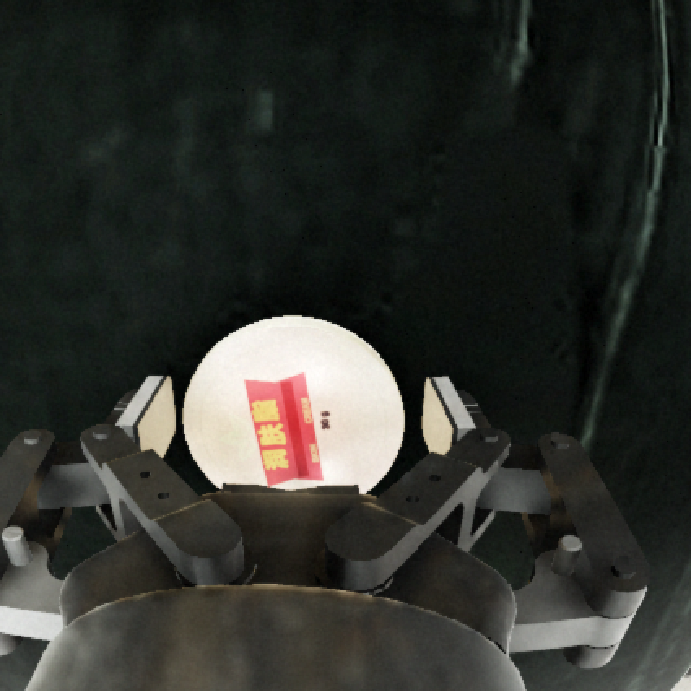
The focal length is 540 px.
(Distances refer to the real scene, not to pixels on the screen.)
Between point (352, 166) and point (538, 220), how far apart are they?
70 mm

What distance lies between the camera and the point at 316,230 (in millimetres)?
178

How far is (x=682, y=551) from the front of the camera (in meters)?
0.25

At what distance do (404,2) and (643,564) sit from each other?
0.567 ft

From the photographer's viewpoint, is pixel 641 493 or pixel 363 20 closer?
pixel 363 20

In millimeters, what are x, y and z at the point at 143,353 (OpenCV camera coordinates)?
(-75, 5, 191)

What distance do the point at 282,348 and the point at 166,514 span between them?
0.09 m

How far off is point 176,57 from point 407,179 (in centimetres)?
8.9

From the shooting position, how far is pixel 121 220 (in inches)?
6.78

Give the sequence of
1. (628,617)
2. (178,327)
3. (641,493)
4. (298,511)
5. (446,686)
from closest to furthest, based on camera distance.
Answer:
(446,686) → (628,617) → (298,511) → (178,327) → (641,493)

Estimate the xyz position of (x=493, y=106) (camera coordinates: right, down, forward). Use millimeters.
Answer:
(52, -80, 165)

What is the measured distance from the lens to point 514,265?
186 mm

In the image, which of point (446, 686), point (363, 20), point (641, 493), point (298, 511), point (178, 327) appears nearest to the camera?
point (446, 686)

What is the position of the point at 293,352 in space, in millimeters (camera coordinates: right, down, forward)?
(-17, 2, 178)

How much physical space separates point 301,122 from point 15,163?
0.11 m

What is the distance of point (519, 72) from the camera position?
6.35 inches

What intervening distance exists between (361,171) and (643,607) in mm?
299

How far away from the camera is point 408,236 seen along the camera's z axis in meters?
0.18

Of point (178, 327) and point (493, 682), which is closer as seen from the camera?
point (493, 682)

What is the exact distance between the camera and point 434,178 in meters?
0.17

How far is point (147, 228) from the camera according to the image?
0.17 m

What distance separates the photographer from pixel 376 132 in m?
0.17

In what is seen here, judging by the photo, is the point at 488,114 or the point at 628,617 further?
the point at 488,114
